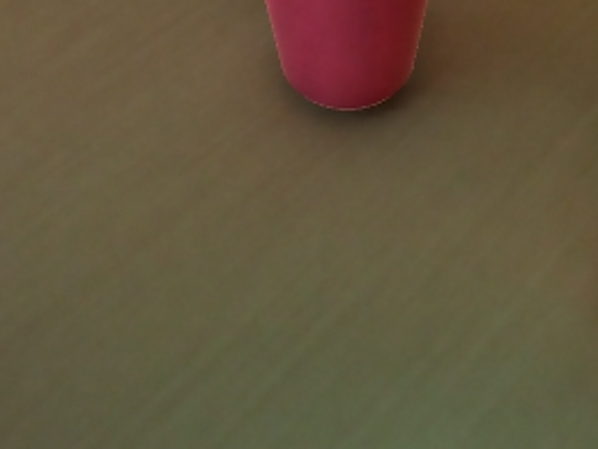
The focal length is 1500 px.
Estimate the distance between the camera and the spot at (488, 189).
60.5cm

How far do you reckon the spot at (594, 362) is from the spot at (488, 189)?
8.9cm

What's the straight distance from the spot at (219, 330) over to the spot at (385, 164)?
10.3cm

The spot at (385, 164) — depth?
61.5cm

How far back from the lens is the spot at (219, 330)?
56.8cm

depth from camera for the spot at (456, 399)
54.6cm

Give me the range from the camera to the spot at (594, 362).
55.3cm

